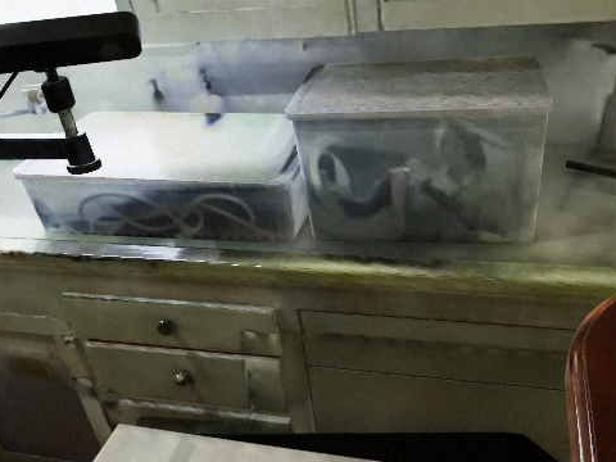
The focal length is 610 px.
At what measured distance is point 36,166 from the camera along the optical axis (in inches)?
49.27

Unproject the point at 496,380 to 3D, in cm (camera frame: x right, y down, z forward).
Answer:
(34.2, 27.2, 109.7)

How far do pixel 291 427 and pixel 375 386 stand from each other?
22.6 cm

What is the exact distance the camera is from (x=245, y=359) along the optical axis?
1224 mm

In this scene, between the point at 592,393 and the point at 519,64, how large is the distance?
726 millimetres

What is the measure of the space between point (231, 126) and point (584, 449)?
0.99 m

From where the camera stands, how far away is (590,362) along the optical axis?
1.846ft

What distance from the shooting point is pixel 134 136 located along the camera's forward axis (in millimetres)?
1322

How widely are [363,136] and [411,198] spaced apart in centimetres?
13.8

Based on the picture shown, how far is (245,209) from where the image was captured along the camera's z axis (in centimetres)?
112.7

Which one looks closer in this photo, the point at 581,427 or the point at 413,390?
the point at 581,427

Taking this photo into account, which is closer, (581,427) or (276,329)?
(581,427)

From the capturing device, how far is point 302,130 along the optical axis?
1.02 m

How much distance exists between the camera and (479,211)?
3.370 ft

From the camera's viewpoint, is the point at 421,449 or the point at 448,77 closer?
the point at 448,77

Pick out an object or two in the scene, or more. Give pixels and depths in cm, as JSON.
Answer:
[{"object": "flat box", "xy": [159, 213], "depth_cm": 118.7}, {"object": "kitchen drawer", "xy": [119, 321], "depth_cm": 125.8}, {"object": "translucent storage box", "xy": [465, 168], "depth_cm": 99.0}, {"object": "translucent lidded box", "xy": [513, 76], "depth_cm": 104.0}]

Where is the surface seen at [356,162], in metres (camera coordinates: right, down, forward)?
(0.081, -0.116, 1.029)

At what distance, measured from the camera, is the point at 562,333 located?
3.289 ft
